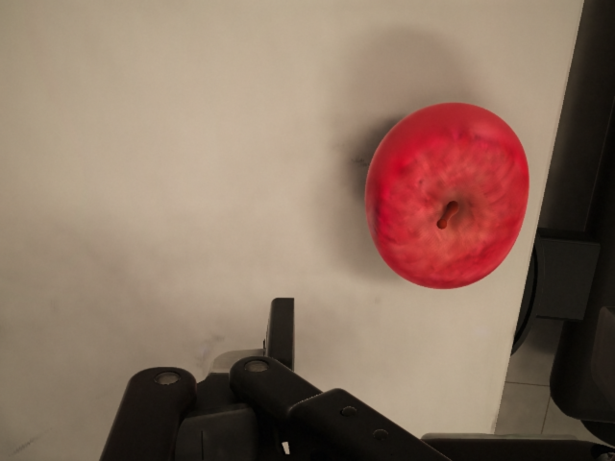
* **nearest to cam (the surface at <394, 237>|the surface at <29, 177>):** the surface at <394, 237>
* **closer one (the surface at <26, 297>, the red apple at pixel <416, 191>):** the red apple at pixel <416, 191>
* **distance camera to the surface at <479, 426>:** 376 mm
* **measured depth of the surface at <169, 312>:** 360 mm
